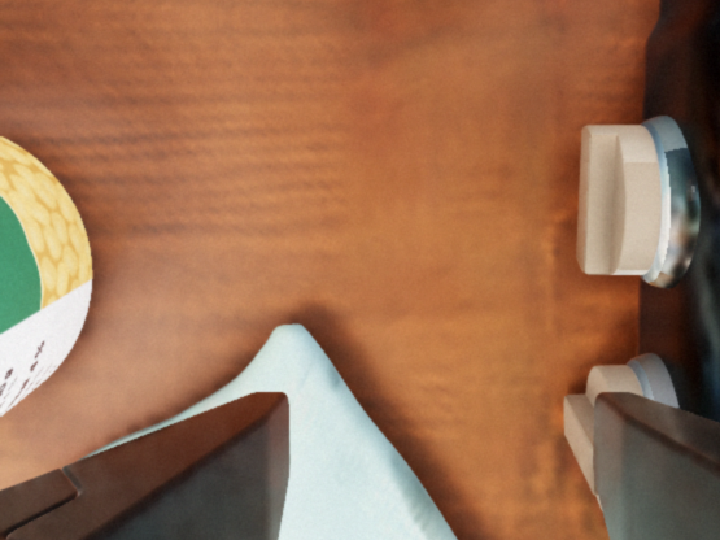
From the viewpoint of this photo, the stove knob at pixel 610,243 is 15.8 centimeters away.
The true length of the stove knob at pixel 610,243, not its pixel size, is 2.8 centimeters.
